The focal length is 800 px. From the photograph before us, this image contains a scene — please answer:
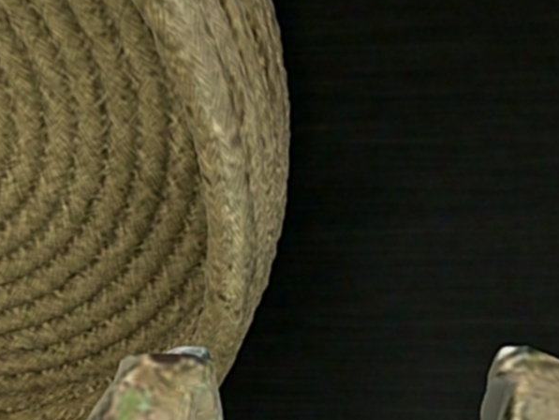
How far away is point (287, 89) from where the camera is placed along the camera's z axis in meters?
0.18

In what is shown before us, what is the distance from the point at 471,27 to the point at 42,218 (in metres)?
0.12

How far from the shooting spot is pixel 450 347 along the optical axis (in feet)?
0.71

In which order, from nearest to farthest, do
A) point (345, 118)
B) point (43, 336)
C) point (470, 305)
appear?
point (345, 118) < point (470, 305) < point (43, 336)

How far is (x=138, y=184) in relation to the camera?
197 millimetres

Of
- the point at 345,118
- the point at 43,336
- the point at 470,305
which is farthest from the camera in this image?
the point at 43,336

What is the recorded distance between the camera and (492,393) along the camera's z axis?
0.337ft

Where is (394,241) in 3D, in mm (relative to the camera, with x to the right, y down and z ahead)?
(29, 8, 200)

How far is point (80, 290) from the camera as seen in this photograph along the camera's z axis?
0.22 meters

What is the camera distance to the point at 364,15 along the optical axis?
171mm

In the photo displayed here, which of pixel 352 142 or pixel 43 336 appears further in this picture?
pixel 43 336

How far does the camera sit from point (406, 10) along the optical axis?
16.9 cm

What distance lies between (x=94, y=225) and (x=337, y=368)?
3.06 inches

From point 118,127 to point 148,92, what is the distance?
12mm

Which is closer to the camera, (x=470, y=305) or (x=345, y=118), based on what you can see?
(x=345, y=118)

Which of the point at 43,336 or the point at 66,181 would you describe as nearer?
the point at 66,181

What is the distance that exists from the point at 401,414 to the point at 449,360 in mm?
25

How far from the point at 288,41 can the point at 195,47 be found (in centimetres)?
5.4

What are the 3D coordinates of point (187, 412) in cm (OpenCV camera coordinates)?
(-1.1, 2.5, 10.0)

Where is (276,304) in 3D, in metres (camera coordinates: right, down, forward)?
(-0.001, 0.025, 0.217)

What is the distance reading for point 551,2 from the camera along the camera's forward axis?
0.535ft

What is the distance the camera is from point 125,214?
0.20m

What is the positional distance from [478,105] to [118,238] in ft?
0.31
